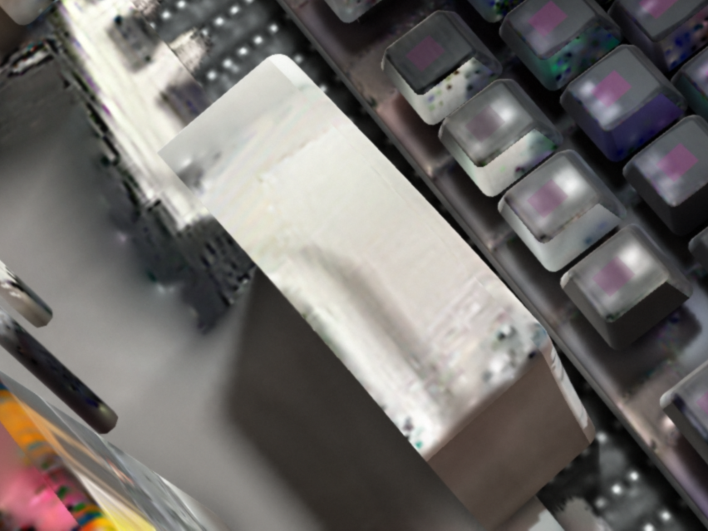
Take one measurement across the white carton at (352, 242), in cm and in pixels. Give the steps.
Actual span: about 9.1 cm
Endpoints: (223, 94), (555, 475)
Apparent span = sqrt((555 - 223)^2 + (475 - 94)^2) = 505 px
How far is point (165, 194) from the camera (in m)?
0.388
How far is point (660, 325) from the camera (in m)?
0.344
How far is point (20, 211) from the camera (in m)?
0.394
